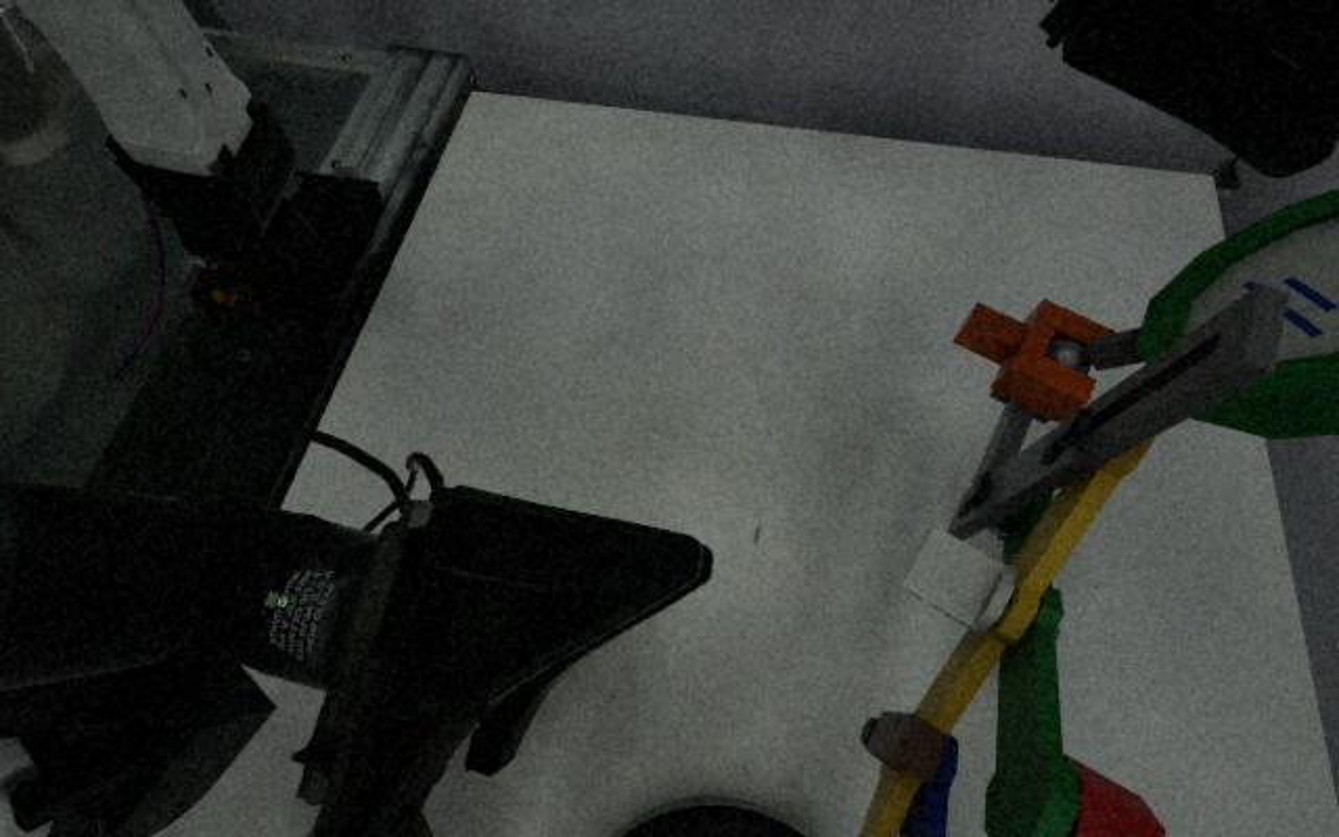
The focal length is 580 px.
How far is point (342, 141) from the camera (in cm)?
56.5
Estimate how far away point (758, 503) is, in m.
0.418
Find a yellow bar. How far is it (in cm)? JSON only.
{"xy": [1065, 507], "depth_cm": 20.1}
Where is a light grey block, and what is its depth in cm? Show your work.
Location: (950, 576)
Opposite edges: (942, 613), (978, 550)
Size in the image = √((978 - 942)² + (613 - 550)²) = 73 px
True size ≈ 2.6 cm
Distance = focal length · true size / size in the image = 580 · 2.6 / 73 = 20.7 cm
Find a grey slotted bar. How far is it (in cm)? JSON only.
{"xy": [1153, 396], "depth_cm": 17.0}
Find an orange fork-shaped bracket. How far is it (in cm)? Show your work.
Location: (1022, 360)
Opposite edges: (1008, 397), (1052, 301)
Size in the image = √((1052 - 1008)² + (397 - 301)²) = 106 px
True size ≈ 5.3 cm
Distance = focal length · true size / size in the image = 580 · 5.3 / 106 = 29.0 cm
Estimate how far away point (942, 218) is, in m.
0.512
